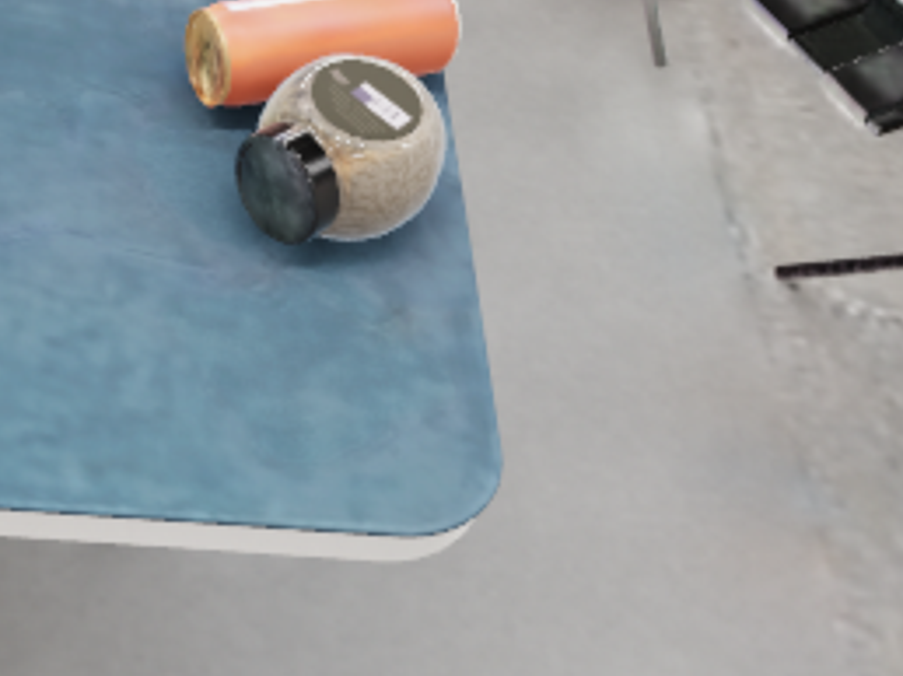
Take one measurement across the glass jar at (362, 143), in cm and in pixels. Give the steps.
True span ≈ 9.5 cm
Edges: (312, 63), (409, 218)
Apparent span = √((409 − 312)² + (218 − 63)²) = 183 px
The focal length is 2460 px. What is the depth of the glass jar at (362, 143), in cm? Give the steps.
Depth = focal length × true span / apparent span = 2460 × 9.5 / 183 = 127.7 cm
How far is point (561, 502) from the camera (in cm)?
215.0
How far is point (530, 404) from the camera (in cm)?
222.2
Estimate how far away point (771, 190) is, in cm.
247.1
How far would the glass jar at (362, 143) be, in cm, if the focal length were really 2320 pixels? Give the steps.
Depth = focal length × true span / apparent span = 2320 × 9.5 / 183 = 120.4 cm
